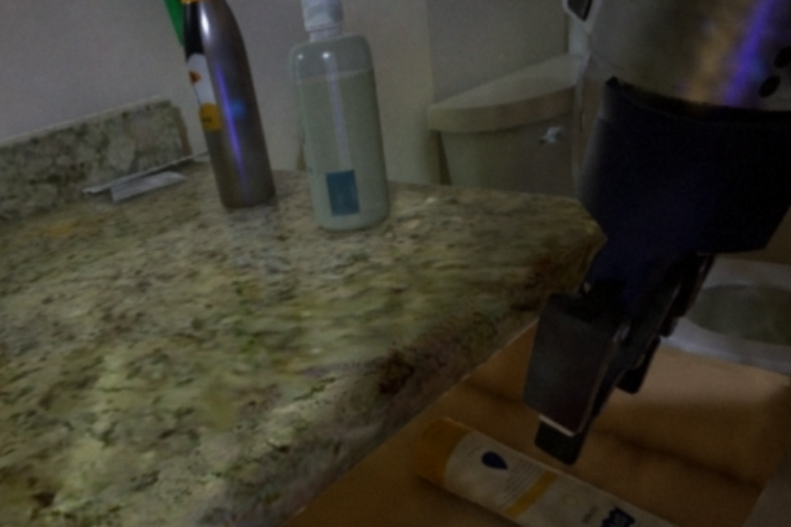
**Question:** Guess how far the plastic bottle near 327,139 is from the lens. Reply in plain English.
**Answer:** In this image, the depth of the plastic bottle near 327,139 is roughly 43.5 cm.

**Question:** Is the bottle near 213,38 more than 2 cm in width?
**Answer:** yes

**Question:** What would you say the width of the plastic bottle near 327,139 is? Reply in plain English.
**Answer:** The real-world width of the plastic bottle near 327,139 is close to 5.7 cm.

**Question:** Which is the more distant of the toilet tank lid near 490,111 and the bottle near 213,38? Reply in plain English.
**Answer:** Between the toilet tank lid near 490,111 and the bottle near 213,38, the object deeper in the scene is the toilet tank lid.

